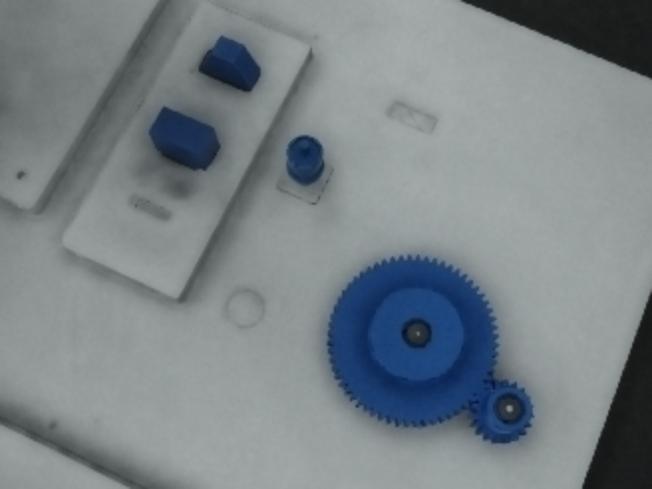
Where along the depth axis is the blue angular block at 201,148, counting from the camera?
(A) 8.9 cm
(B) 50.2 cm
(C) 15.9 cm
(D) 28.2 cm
(D)
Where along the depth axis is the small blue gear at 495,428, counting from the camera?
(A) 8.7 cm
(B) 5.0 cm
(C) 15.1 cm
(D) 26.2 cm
(D)
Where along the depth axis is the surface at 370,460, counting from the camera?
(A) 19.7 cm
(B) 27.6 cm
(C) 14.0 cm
(B)
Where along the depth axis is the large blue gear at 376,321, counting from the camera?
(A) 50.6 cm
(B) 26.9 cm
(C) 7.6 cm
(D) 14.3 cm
(B)
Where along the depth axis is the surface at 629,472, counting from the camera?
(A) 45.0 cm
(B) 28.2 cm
(B)
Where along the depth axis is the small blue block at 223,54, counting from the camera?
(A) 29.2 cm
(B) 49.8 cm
(A)
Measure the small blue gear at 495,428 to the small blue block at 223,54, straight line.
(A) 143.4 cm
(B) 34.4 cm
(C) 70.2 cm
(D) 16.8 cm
(D)
